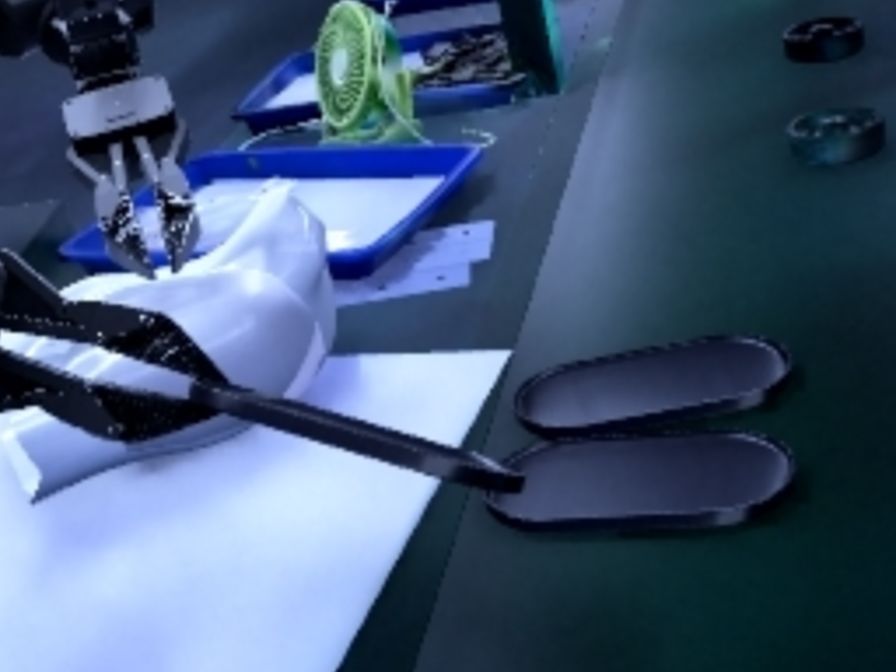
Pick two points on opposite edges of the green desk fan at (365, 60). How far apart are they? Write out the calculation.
Physical size: about 14.2 cm
Opposite edges: (362, 4), (371, 146)
Size in pixels = sqrt((371 - 362)^2 + (146 - 4)^2) = 142 px
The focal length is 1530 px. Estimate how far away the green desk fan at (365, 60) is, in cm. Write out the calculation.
Depth = focal length * physical size / size in pixels = 1530 * 14.2 / 142 = 153.0 cm
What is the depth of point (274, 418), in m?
0.750
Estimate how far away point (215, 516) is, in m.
0.970
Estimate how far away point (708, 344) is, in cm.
102.7
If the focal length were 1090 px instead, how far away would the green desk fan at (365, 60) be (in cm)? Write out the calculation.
Depth = focal length * physical size / size in pixels = 1090 * 14.2 / 142 = 109.0 cm
